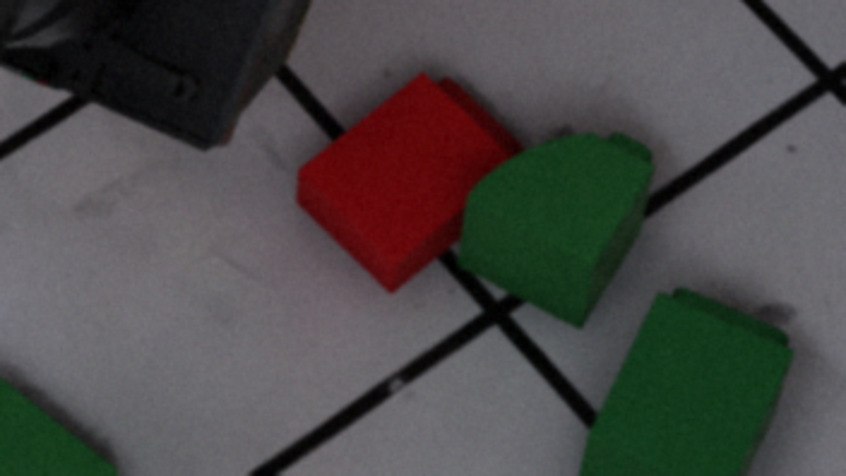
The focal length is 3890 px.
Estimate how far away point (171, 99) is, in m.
0.737
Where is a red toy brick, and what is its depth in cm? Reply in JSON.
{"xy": [359, 179], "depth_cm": 86.4}
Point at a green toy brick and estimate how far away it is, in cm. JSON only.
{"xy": [705, 354], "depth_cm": 82.5}
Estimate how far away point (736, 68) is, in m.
0.900
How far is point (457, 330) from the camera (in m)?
0.863
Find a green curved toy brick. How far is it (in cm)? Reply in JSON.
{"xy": [585, 219], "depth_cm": 84.2}
